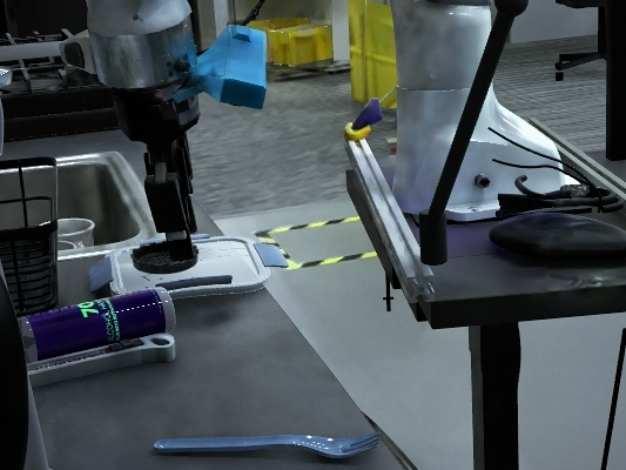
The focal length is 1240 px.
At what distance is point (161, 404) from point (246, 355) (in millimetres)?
118

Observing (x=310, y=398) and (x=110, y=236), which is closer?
(x=310, y=398)

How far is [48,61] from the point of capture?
7.718 feet

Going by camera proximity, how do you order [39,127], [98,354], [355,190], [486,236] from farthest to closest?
[39,127]
[355,190]
[486,236]
[98,354]

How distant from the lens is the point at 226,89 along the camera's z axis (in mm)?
1026

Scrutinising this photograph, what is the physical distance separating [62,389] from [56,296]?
12.4 cm

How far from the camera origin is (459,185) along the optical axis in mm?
1384

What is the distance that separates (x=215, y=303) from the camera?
1263 mm

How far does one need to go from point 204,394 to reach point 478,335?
0.533m

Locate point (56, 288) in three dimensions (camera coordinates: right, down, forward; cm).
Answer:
(-24.6, 5.1, 119.1)

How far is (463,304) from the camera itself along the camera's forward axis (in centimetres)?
114.9

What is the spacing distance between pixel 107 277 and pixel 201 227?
249mm

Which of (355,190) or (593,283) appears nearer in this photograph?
(593,283)

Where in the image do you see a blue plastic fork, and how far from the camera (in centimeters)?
[347, 444], 93.0 centimeters

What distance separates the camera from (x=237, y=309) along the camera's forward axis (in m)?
1.242

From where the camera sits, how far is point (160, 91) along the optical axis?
1052 mm

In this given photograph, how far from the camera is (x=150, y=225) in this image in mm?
1547

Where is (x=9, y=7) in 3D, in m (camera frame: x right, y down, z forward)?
(-0.693, -0.520, 2.839)

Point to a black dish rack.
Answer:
(41, 160)
